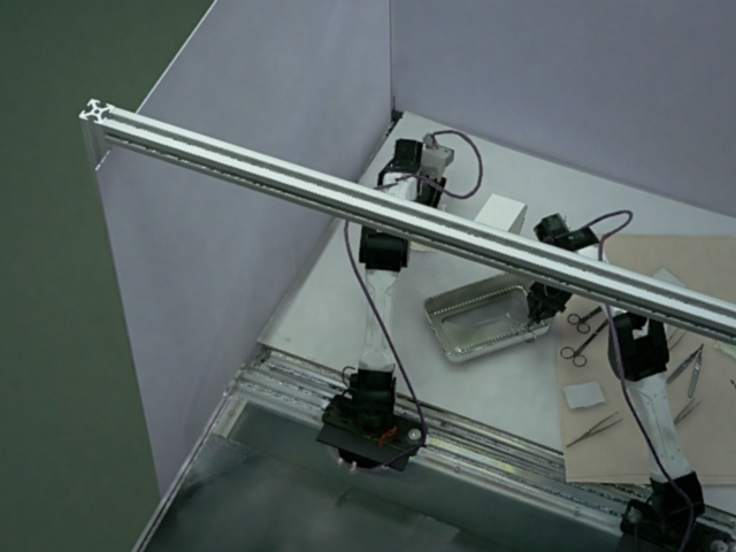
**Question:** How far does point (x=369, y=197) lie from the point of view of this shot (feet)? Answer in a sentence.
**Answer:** Seen from the camera, point (x=369, y=197) lies at a depth of 8.2 ft.

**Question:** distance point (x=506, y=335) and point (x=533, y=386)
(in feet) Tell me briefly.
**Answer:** Straight-line distance, point (x=506, y=335) to point (x=533, y=386): 0.4 ft.

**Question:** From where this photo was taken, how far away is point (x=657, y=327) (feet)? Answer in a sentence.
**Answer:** The distance between the lens and point (x=657, y=327) is 10.2 ft.

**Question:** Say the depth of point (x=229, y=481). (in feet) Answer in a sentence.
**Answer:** In this image, the depth of point (x=229, y=481) is roughly 11.0 ft.

